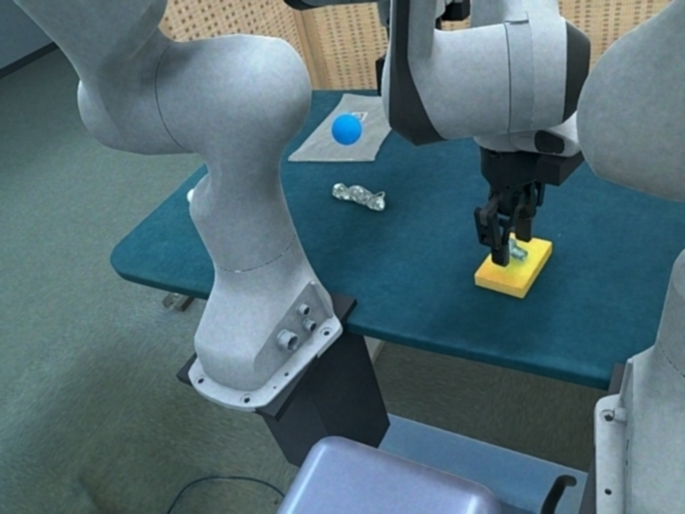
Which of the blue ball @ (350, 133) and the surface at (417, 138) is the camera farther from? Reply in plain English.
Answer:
The blue ball @ (350, 133) sits farther back.
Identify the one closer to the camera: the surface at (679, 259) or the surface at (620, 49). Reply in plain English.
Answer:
Closer: the surface at (620, 49)
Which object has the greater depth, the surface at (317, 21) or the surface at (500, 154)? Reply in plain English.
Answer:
The surface at (317, 21) is farther.
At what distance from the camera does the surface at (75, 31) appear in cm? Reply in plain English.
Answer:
It's roughly 40.6 centimetres from the lens.
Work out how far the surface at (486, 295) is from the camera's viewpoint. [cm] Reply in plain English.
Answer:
71.1 centimetres, roughly.
